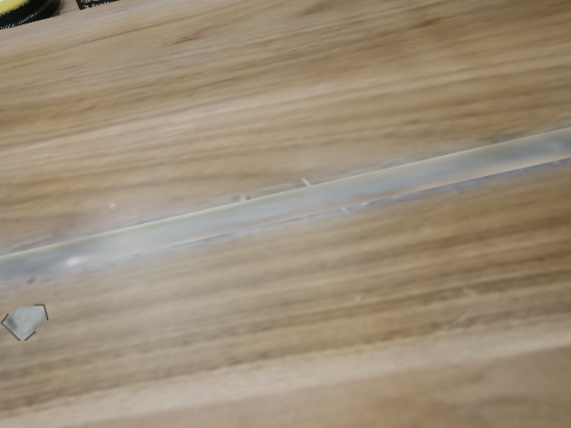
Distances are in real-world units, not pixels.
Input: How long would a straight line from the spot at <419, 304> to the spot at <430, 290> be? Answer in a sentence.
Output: The spot at <419, 304> and the spot at <430, 290> sit about 7 millimetres from each other.
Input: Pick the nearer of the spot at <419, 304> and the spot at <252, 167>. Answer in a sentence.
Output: Of the spot at <419, 304> and the spot at <252, 167>, the shallower in depth is the spot at <419, 304>.
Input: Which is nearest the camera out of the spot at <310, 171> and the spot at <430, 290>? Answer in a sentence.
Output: In the depth comparison of the spot at <310, 171> and the spot at <430, 290>, the closer one is the spot at <430, 290>.
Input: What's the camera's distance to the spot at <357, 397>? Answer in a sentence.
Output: The camera is separated from the spot at <357, 397> by 200 millimetres.
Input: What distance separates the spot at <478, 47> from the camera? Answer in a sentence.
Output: The spot at <478, 47> has a depth from the camera of 325 millimetres.
